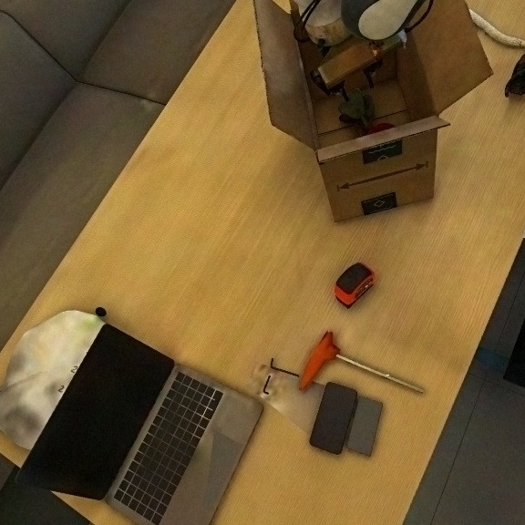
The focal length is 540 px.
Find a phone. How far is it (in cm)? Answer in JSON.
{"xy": [345, 398], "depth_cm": 97.6}
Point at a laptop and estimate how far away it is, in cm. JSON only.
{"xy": [65, 459], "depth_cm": 92.8}
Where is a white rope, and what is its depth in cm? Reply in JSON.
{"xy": [494, 33], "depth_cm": 121.4}
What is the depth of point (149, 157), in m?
1.339
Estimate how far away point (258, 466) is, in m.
0.979
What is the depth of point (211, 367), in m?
1.077
